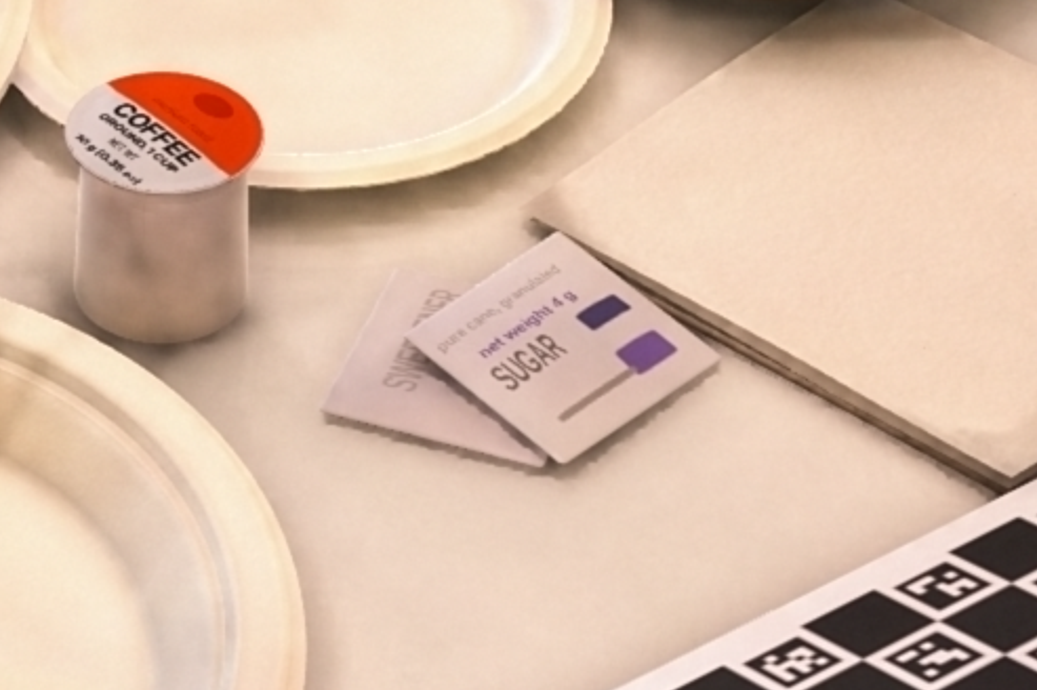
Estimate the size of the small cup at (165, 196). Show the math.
Actual size ~ 5.9 cm
Opposite edges: (165, 71), (165, 342)
Apparent size = 342 - 71 = 271 px
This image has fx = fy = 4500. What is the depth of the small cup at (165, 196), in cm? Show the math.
Depth = focal length * actual size / apparent size = 4500 * 5.9 / 271 = 98.0 cm
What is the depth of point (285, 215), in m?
1.021
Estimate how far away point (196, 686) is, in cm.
88.5
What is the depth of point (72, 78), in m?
1.053
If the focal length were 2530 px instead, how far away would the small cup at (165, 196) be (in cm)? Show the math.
Depth = focal length * actual size / apparent size = 2530 * 5.9 / 271 = 55.1 cm
